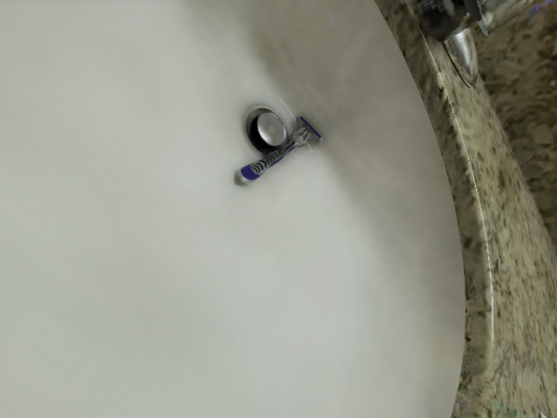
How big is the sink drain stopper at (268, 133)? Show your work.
True size: about 3.6 cm
Edge pixels: (268, 113), (268, 146)
Apparent size = 146 - 113 = 33 px
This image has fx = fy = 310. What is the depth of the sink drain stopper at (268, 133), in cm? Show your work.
Depth = focal length * true size / apparent size = 310 * 3.6 / 33 = 33.8 cm
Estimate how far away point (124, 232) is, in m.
0.198
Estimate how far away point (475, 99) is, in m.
0.309
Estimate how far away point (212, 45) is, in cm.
29.4
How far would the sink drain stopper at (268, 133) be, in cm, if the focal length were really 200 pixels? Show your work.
Depth = focal length * true size / apparent size = 200 * 3.6 / 33 = 21.8 cm
